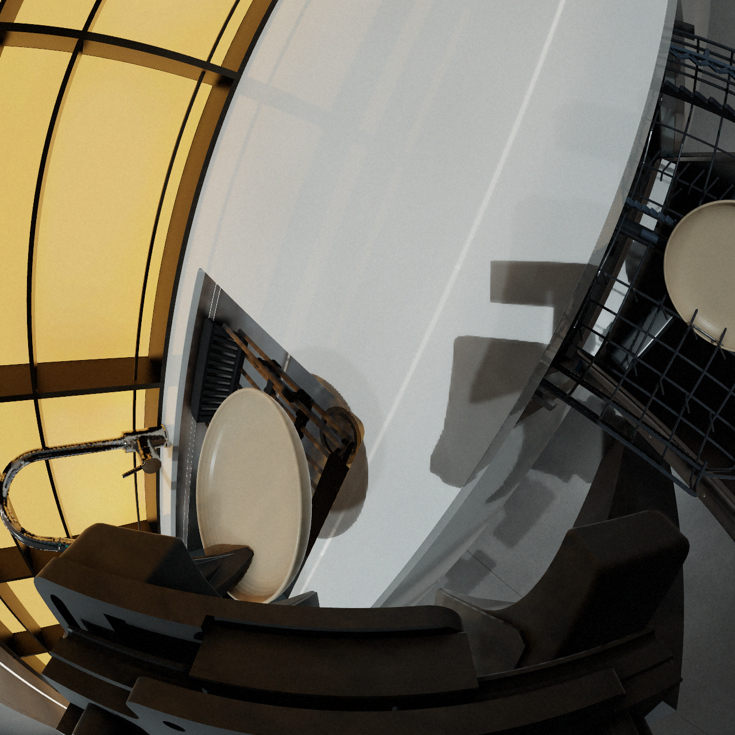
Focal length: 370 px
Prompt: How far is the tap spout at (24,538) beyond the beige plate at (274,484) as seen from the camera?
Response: Something like 87 millimeters.

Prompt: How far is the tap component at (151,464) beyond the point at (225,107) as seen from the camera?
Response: Something like 150 millimeters.

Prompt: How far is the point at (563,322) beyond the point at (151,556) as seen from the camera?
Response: Something like 168 millimeters.

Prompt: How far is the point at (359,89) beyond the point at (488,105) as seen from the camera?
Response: Something like 80 millimeters.

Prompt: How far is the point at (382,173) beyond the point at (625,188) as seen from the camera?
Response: Something like 105 millimeters.

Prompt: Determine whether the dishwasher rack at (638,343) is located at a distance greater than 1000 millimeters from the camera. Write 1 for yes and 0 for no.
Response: 0

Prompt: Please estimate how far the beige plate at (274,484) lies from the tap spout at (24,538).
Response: My estimate is 543 millimeters.

